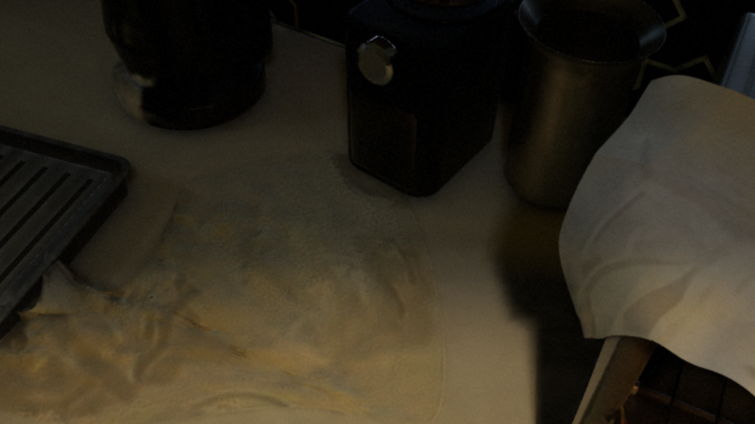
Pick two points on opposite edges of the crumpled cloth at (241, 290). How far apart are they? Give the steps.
True size ≈ 34.3 cm
Endpoints: (42, 288), (437, 292)
Size in the image = √((437 − 42)² + (292 − 288)²) = 395 px
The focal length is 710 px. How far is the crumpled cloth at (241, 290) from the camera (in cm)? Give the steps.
Depth = focal length × true size / size in the image = 710 × 34.3 / 395 = 61.7 cm
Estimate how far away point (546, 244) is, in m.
0.700
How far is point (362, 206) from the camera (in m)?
0.713
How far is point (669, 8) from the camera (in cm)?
67.6
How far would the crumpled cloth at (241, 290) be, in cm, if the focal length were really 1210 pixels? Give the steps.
Depth = focal length × true size / size in the image = 1210 × 34.3 / 395 = 105.1 cm
